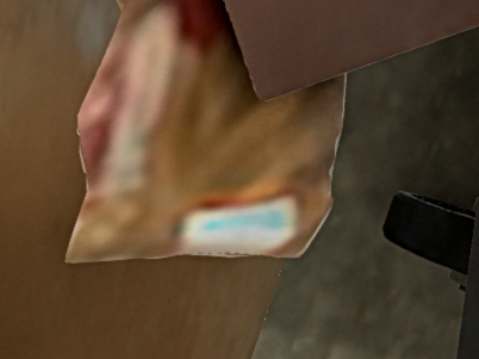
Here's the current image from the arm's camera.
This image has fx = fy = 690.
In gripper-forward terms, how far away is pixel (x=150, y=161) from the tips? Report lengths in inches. 1.0 in.
